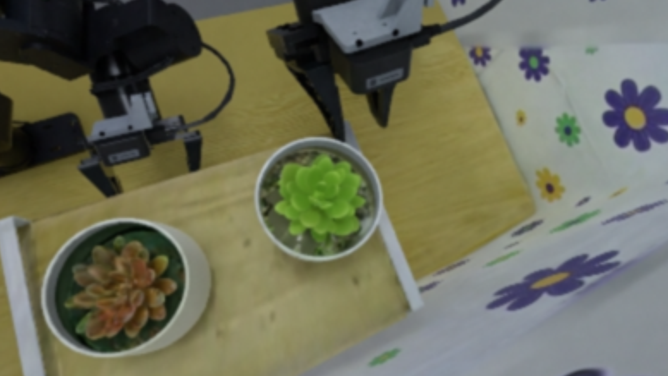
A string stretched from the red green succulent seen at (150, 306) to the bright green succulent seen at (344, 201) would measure 0.15 m.
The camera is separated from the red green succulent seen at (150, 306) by 0.28 m.
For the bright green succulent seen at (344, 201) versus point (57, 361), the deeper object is point (57, 361).
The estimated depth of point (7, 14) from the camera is 0.38 m.
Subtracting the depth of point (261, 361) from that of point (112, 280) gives -0.07 m.
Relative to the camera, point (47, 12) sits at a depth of 0.38 m.
